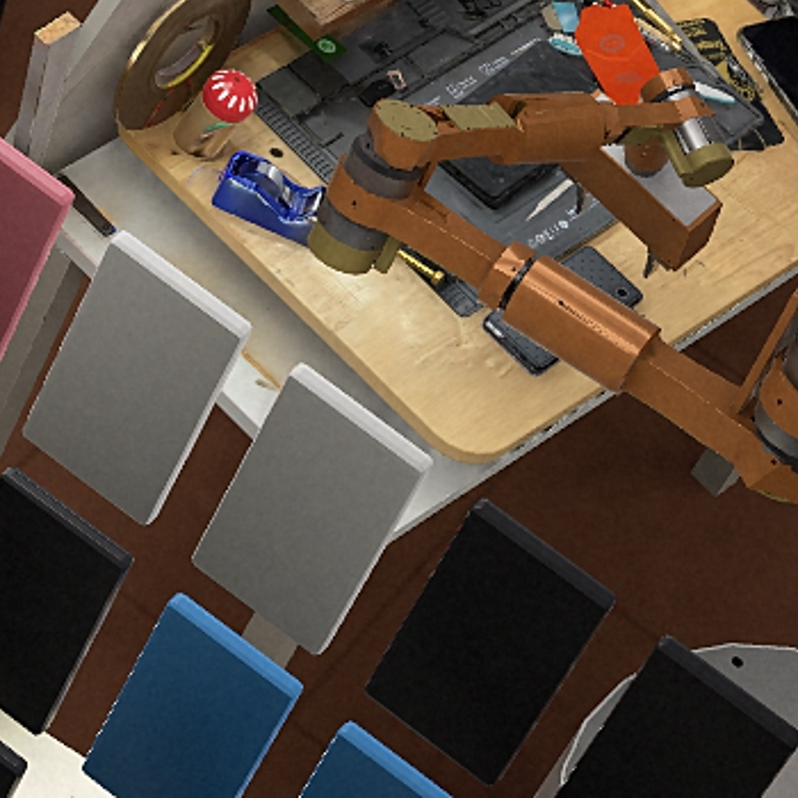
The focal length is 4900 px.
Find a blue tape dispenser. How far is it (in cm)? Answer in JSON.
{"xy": [286, 206], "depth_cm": 455.3}
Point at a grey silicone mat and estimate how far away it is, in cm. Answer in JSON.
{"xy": [411, 35], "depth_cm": 474.4}
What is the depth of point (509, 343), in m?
4.53
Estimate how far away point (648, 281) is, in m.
4.64
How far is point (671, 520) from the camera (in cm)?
552.6
